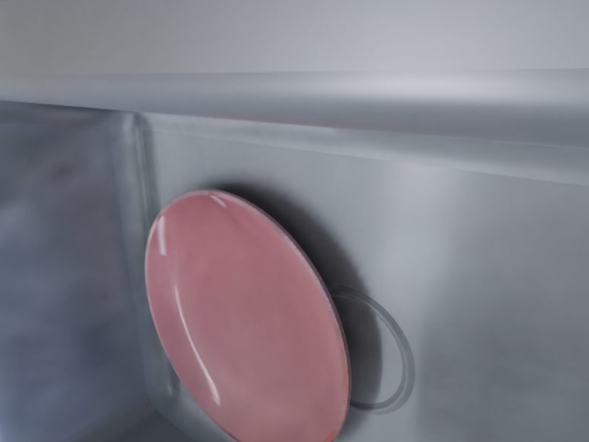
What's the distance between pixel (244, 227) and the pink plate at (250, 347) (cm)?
4.7

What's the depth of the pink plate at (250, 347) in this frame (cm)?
15.2

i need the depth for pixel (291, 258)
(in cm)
12.2

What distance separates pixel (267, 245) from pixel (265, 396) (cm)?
6.1

